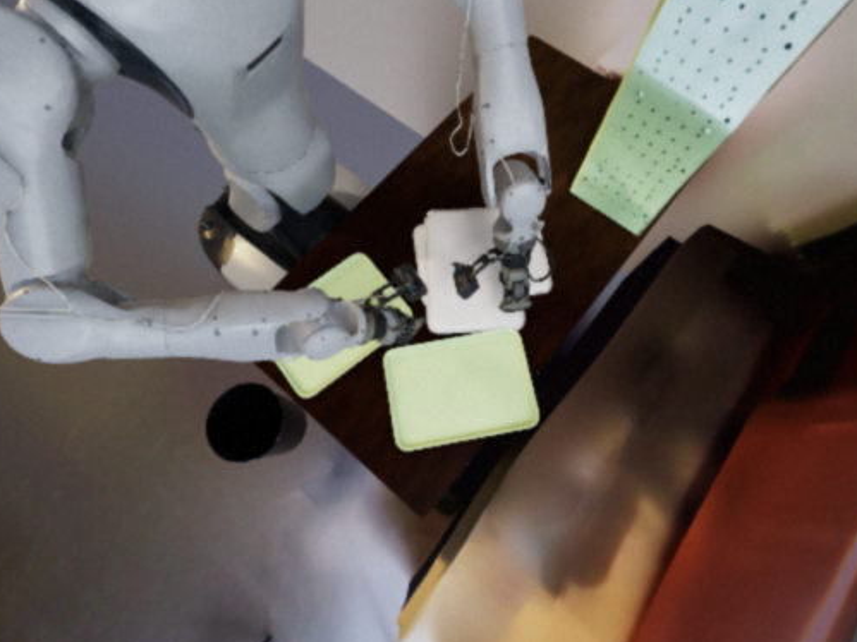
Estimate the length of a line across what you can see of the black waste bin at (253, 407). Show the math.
Physical size ~ 26.6 cm
Opposite edges: (246, 382), (263, 458)
Size in the image = sqrt((263 - 246)**2 + (458 - 382)**2) = 78 px
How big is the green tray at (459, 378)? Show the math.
Physical size ~ 30.5 cm
Opposite edges: (389, 401), (530, 375)
Size in the image = sqrt((530 - 389)**2 + (401 - 375)**2) = 143 px
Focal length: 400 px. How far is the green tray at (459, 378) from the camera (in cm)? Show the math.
Distance from the camera = focal length * physical size / size in the image = 400 * 30.5 / 143 = 85.3 cm
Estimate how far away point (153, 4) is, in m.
0.441
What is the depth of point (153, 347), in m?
0.539
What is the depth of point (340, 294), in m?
0.915
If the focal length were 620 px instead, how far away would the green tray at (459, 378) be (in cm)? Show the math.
Distance from the camera = focal length * physical size / size in the image = 620 * 30.5 / 143 = 132.2 cm
